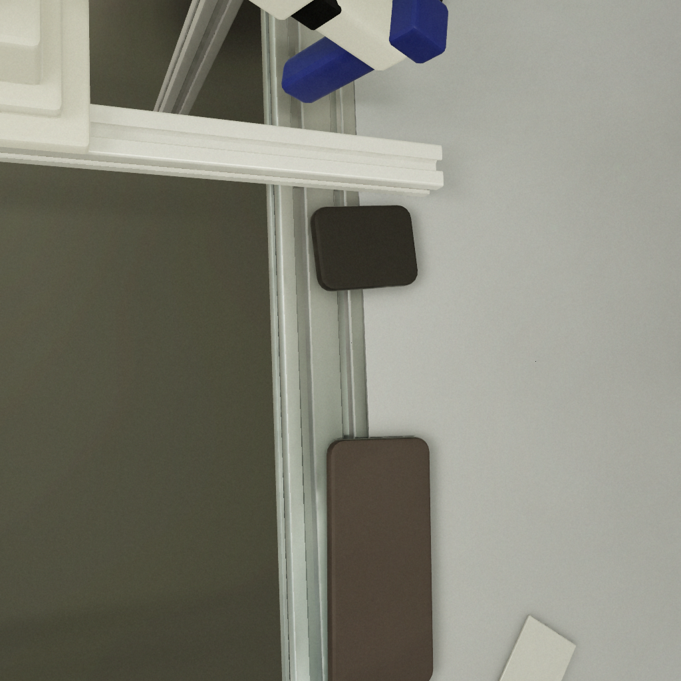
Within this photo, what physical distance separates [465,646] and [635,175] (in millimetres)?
412

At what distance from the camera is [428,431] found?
1.638ft

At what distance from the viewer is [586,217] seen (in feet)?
1.883

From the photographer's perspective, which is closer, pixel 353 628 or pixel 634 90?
pixel 353 628

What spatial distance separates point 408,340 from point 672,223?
11.35 inches

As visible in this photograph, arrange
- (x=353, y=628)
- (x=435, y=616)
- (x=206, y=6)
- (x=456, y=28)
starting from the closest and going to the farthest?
(x=353, y=628)
(x=435, y=616)
(x=456, y=28)
(x=206, y=6)

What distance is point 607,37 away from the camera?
0.599 m

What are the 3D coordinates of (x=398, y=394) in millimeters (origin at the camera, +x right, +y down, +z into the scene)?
(41, 39, 492)

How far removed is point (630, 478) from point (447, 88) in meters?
0.346

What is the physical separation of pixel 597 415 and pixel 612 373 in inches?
1.52

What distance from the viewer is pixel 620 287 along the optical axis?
58.2cm

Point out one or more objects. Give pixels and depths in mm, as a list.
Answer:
- flat dark case [366,576]: 460 mm
- flat black case [349,242]: 475 mm

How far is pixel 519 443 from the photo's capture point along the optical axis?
529 mm

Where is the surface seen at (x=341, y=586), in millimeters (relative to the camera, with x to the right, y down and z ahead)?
(1, 161, 453)

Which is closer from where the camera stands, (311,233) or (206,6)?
(311,233)

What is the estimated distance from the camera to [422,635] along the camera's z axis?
0.473m

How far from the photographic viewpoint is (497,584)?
0.512 m

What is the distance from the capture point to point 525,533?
0.525 m
